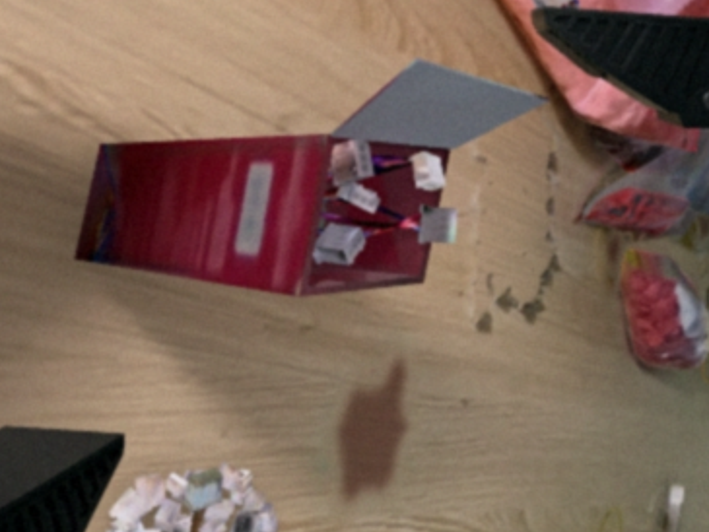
Operator: Between pixel x=154, y=175 and pixel x=340, y=154, which is further from where the shot was taken?
Robot: pixel x=154, y=175
Operator: Find the depth of the wire connector near x=432, y=179. (Unit: cm) Roughly is fine. Write numbers in words.
Robot: twenty-two centimetres
Operator: How far back from the lens is pixel x=123, y=195? (Unit: cm) Roughly is fine. Write numbers in words.
Robot: twenty-seven centimetres
Operator: I want to know how far pixel x=303, y=253 is from the camera. (Unit: cm) Roughly is fine. Write numbers in words.
Robot: twenty-one centimetres
Operator: camera to pixel x=101, y=463 distance pls
(Unit: cm) Roughly is fine. Write numbers in words.
Robot: eighteen centimetres
Operator: Distance from the wire connector near x=432, y=179 to pixel x=303, y=253? (Unit: cm) Roughly is fine. Write numbers in words.
Robot: four centimetres
Operator: How far off is pixel x=335, y=134 from whoever took this picture? (Unit: cm) Roughly is fine. Write numbers in words.
Robot: twenty-one centimetres
